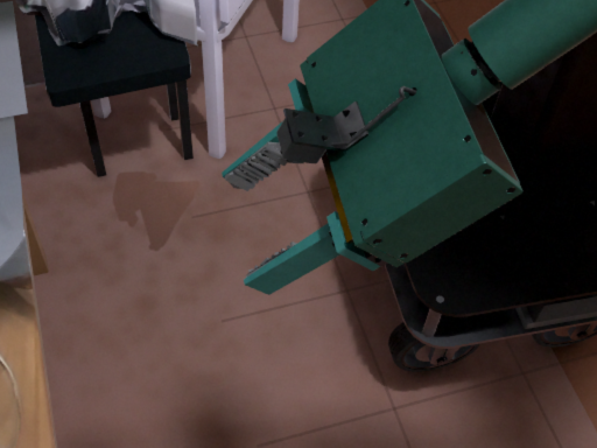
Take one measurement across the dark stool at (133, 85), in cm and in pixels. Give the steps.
Physical size ≈ 25.6 cm
Opposite edges: (49, 99), (189, 77)
Apparent size = √((189 - 49)² + (99 - 77)²) = 142 px
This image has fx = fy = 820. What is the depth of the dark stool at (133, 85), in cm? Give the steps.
Depth = focal length × physical size / apparent size = 820 × 25.6 / 142 = 147.8 cm
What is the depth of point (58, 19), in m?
1.48
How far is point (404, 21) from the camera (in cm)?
49.5
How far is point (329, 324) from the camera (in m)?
1.66
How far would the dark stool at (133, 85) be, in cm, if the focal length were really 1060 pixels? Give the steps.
Depth = focal length × physical size / apparent size = 1060 × 25.6 / 142 = 191.1 cm
